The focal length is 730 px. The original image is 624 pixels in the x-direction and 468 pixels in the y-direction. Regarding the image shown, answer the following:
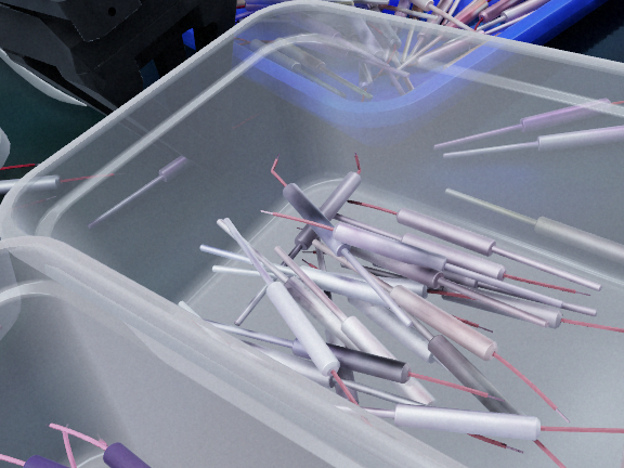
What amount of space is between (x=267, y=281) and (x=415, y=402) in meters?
0.061

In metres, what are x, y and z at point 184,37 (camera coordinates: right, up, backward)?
(-0.059, 0.091, -0.342)

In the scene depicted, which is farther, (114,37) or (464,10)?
(464,10)

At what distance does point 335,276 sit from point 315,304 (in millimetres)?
11

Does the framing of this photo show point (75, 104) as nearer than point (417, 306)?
No

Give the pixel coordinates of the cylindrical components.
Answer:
(392, 251)

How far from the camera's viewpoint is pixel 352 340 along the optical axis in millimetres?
214

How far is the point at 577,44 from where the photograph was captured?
328 millimetres

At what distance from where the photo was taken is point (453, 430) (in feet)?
0.606

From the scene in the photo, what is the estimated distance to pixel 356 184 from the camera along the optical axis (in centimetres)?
26.4

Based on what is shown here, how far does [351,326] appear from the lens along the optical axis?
214mm

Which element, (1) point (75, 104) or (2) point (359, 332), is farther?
(1) point (75, 104)

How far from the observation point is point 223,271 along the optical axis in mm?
245

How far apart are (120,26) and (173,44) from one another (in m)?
0.067

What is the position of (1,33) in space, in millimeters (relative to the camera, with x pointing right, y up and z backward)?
(-108, 70, -257)

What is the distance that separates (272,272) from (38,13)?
11.0cm

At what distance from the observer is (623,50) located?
319 millimetres

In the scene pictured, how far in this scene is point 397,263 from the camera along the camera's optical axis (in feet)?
0.746
